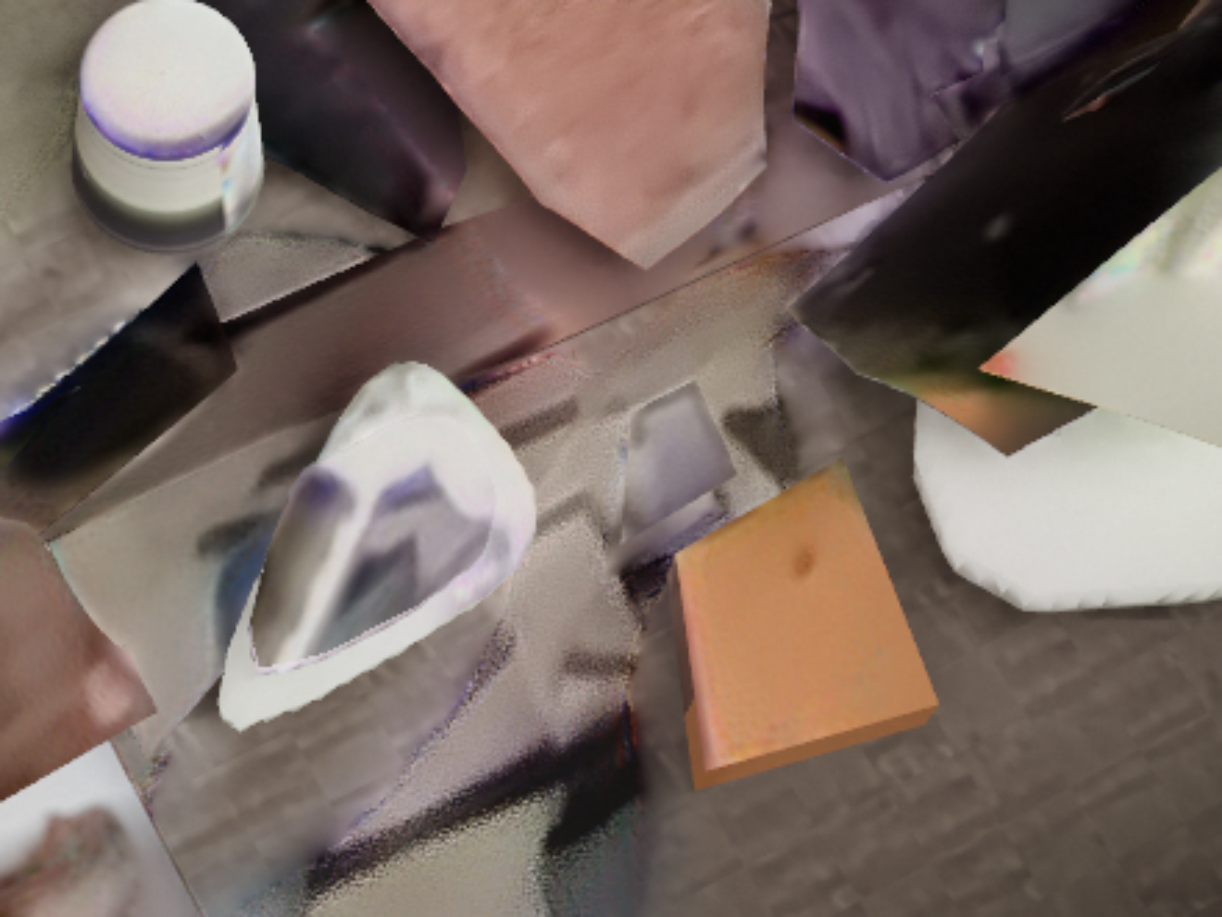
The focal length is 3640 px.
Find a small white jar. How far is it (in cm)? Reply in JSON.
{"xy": [137, 148], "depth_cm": 147.1}
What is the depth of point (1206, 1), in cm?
156.9
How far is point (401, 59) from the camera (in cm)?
158.8
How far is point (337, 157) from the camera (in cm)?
156.3
